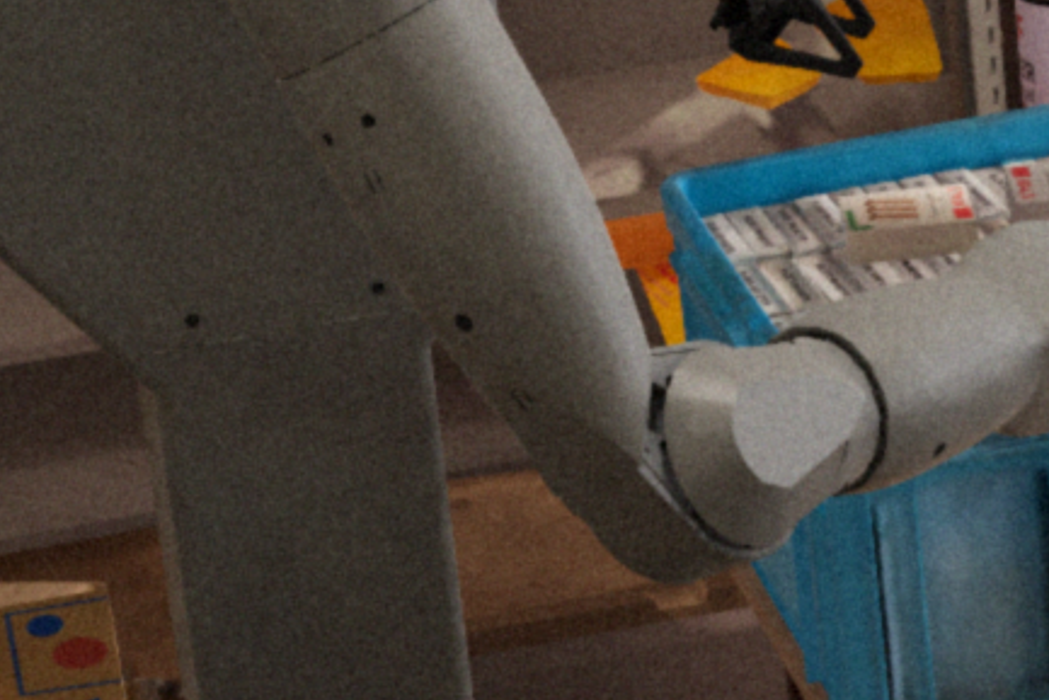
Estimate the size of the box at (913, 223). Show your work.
Physical size ≈ 9.1 cm
Edge pixels: (843, 231), (975, 217)
Apparent size = √((975 - 843)² + (231 - 217)²) = 133 px
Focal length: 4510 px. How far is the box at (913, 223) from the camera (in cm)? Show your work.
Depth = focal length × physical size / apparent size = 4510 × 9.1 / 133 = 308.6 cm
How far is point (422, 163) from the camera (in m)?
2.25
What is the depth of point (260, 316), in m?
2.50
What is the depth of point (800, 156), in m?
3.19
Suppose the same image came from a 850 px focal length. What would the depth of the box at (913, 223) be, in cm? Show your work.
Depth = focal length × physical size / apparent size = 850 × 9.1 / 133 = 58.2 cm
